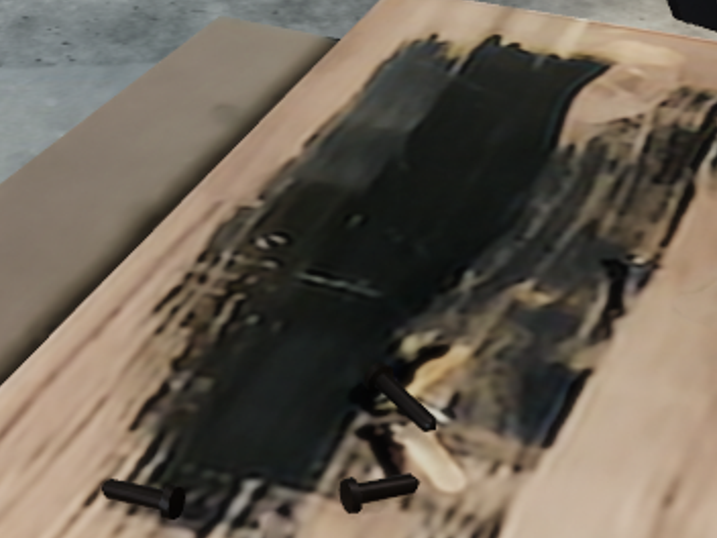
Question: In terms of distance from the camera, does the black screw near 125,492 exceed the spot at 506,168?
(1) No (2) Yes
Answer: 1

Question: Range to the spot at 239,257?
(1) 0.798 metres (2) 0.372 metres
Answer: 2

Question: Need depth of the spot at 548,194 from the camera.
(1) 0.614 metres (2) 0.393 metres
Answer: 2

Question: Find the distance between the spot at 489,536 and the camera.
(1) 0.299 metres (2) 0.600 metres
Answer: 1

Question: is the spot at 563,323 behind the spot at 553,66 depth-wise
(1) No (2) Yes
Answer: 1

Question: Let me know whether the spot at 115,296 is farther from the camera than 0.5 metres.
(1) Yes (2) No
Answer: 2

